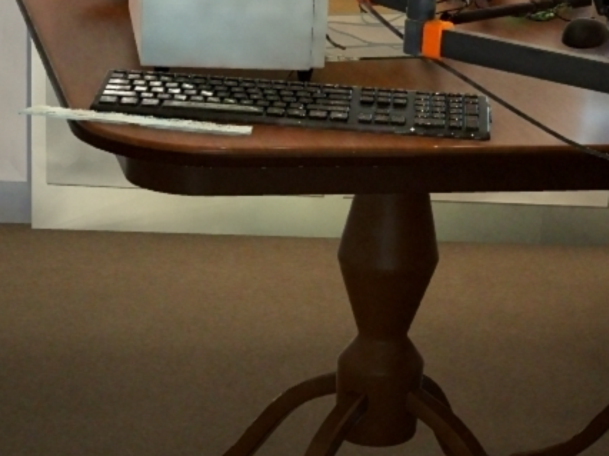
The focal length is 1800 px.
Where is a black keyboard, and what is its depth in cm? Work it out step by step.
Position in the image: (226, 100)
Edges: (97, 90), (491, 118)
Apparent size = √((491 - 97)² + (118 - 90)²) = 395 px
Real size ≈ 45.2 cm
Distance = focal length × real size / apparent size = 1800 × 45.2 / 395 = 206.0 cm
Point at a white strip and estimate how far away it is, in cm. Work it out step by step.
Position in the image: (77, 116)
Edges: (24, 108), (251, 132)
Apparent size = √((251 - 24)² + (132 - 108)²) = 228 px
Real size ≈ 25.5 cm
Distance = focal length × real size / apparent size = 1800 × 25.5 / 228 = 201.3 cm
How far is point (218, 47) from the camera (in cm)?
217.0
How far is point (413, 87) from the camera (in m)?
2.245
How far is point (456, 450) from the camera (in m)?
2.595
